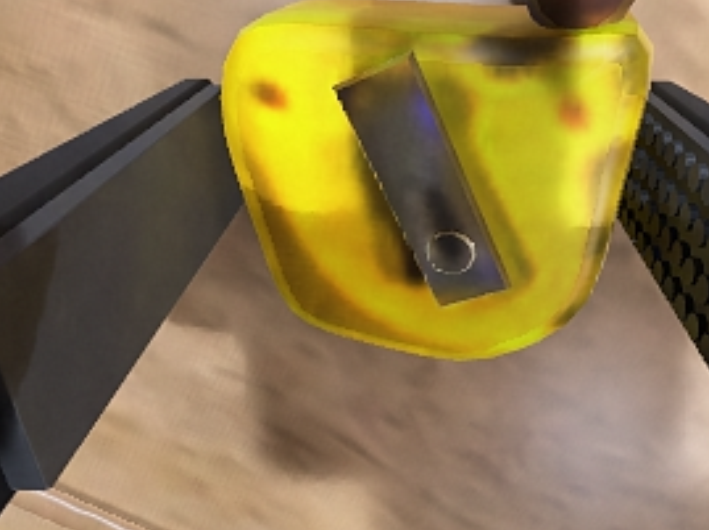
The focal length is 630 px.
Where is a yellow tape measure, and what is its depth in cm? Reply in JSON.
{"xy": [378, 125], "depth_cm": 8.1}
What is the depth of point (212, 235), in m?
0.092
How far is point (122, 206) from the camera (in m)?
0.065
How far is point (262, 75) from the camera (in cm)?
8.4
